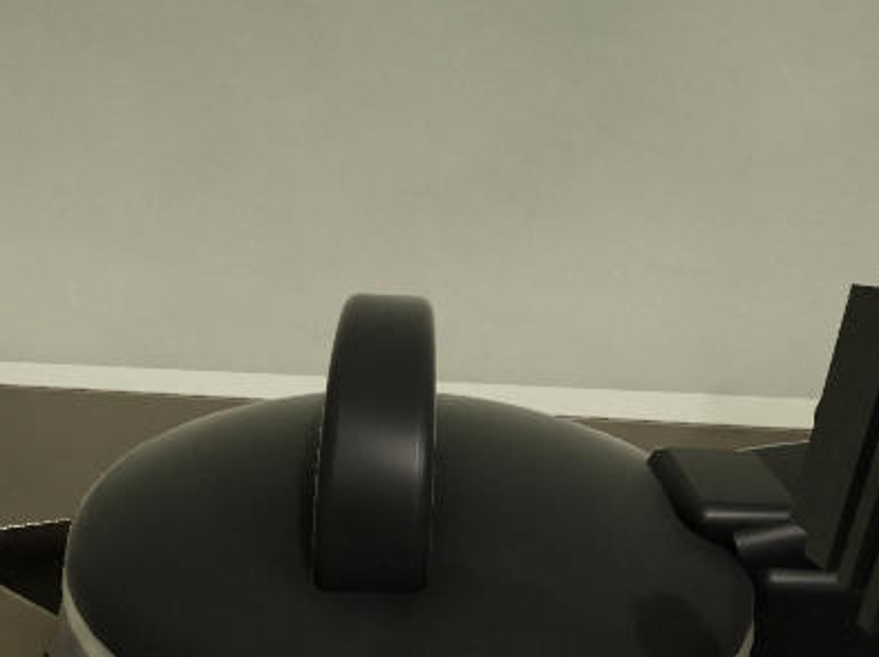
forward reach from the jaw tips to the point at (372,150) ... 21.4 cm.
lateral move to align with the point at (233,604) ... Left by 1.6 cm.
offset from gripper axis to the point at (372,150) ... Left by 0.6 cm and down by 2.0 cm.
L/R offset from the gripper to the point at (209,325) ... Left by 5.9 cm.
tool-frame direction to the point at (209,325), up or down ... Down.
